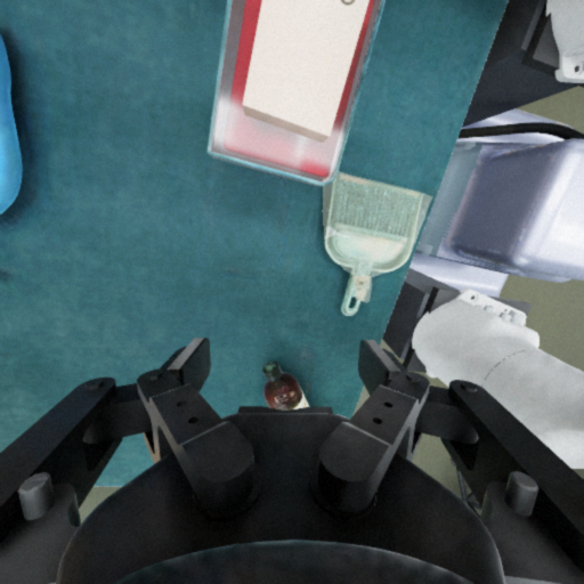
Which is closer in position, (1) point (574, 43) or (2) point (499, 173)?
(1) point (574, 43)

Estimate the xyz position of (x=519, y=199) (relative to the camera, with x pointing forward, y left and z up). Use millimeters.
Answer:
(439, -394, 161)

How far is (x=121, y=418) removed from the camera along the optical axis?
0.091 m

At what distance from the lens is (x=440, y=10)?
0.320 m

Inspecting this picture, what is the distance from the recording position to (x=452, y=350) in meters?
0.399

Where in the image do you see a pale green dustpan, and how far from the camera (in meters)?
[365,222], 0.372 meters

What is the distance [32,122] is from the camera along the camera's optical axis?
0.309 meters

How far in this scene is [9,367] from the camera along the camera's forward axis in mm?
409

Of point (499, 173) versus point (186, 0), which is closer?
point (186, 0)

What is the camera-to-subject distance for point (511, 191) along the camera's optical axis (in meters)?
0.455

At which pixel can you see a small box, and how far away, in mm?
(309,63), 138 mm

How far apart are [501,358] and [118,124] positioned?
1.903 ft

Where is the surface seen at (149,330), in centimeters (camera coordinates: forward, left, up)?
(41.6, 23.3, -6.3)

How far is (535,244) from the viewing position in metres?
0.420

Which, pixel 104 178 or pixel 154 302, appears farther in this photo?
pixel 154 302

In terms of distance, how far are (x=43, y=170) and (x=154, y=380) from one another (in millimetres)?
401

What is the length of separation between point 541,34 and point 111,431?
1.966ft

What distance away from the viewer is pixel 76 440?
72 mm

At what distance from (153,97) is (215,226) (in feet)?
0.547
